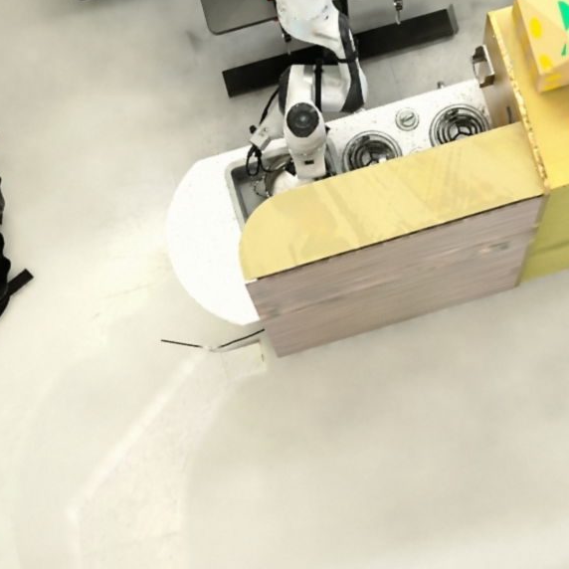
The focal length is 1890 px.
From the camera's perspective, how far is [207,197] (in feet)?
13.811

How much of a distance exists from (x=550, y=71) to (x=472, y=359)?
1.210 meters

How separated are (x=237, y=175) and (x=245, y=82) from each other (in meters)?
0.608

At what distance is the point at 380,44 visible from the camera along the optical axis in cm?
480.5

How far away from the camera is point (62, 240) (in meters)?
4.796

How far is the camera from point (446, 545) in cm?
459.7

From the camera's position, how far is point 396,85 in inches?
189.74

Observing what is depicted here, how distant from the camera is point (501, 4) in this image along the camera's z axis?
4.842 meters

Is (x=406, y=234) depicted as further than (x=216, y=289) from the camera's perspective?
No

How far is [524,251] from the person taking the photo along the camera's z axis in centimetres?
424.6

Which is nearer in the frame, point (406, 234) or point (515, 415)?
point (406, 234)

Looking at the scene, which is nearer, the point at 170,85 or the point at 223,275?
the point at 223,275

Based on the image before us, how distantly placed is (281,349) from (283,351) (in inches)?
1.47

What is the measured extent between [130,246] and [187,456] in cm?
55.1

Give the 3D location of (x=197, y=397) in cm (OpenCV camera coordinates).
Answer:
(-21.6, 28.0, 470.1)

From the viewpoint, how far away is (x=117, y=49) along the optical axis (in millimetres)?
4881

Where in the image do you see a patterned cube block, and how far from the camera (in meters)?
[560,49], 3.601 meters

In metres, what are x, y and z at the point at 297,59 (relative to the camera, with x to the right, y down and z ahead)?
(0.034, -0.573, 4.810)
